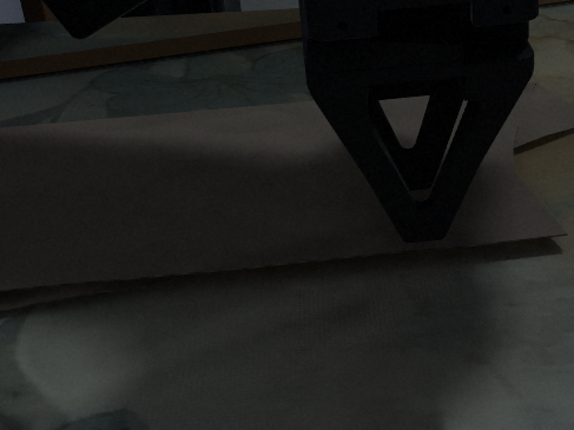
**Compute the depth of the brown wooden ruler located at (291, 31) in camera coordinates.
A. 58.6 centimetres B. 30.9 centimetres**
A.

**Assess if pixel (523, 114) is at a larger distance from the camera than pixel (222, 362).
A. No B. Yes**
B.

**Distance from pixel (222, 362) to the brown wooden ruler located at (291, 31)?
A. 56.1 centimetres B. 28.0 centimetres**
B.

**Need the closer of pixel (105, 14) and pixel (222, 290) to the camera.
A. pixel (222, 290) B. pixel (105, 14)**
B.

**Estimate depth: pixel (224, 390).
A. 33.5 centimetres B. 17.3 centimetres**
A.

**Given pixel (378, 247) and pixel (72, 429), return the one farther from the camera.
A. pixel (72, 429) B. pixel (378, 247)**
B.

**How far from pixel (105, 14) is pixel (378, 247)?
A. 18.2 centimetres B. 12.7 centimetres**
B.

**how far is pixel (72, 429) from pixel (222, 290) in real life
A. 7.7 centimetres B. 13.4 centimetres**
A.

